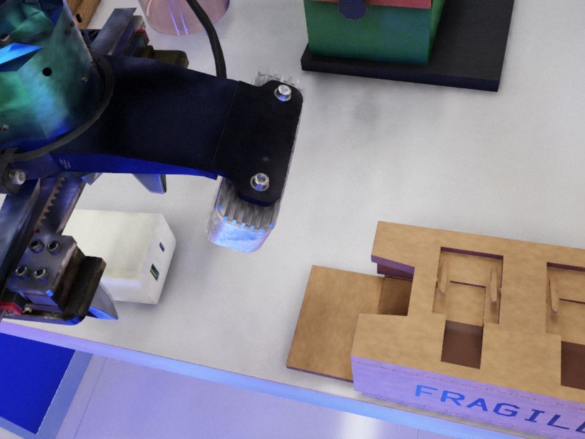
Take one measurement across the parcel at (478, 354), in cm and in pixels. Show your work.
True span ~ 8.2 cm
Edge pixels: (470, 419), (495, 236)
Apparent span = sqrt((495 - 470)**2 + (419 - 236)**2) = 185 px
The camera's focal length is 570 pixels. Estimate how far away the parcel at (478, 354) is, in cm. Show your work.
Depth = focal length * true span / apparent span = 570 * 8.2 / 185 = 25.3 cm
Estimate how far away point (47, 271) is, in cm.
19.8
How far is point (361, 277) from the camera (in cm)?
30.6
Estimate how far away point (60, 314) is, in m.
0.208
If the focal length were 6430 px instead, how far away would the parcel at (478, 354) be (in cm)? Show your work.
Depth = focal length * true span / apparent span = 6430 * 8.2 / 185 = 285.0 cm
